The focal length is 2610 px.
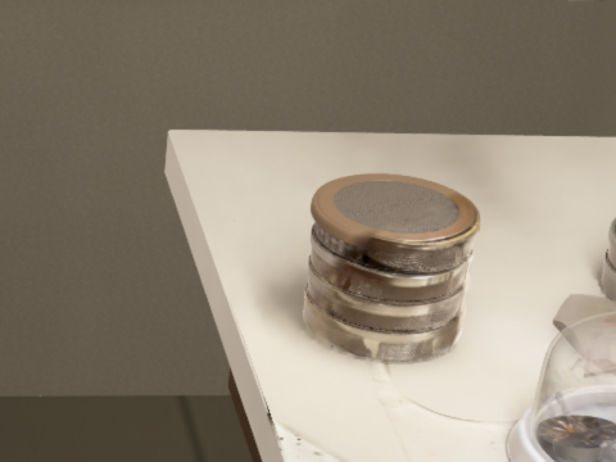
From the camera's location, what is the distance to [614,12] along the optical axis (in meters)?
2.874

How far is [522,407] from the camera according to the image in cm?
105.8

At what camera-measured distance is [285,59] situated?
2.900 m

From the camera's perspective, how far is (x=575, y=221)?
4.040 feet

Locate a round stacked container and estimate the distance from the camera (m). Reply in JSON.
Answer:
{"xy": [402, 309], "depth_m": 1.071}

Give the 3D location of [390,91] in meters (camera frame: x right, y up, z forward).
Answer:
(0.093, 0.157, 2.941)

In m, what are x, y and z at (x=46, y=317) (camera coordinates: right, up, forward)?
(-0.298, -0.099, 2.982)

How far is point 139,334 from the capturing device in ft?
9.888

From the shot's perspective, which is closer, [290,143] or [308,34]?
[290,143]

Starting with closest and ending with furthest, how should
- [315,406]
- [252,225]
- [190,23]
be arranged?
[315,406], [252,225], [190,23]

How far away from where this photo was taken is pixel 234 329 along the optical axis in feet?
3.621

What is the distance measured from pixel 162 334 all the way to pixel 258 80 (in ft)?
1.081

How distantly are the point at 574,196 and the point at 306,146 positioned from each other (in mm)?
133

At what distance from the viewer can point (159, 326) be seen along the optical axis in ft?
9.891

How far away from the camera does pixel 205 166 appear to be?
1247 millimetres

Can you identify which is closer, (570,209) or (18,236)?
(570,209)

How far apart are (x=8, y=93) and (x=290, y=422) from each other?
187.0cm

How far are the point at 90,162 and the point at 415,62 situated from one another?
0.380 meters
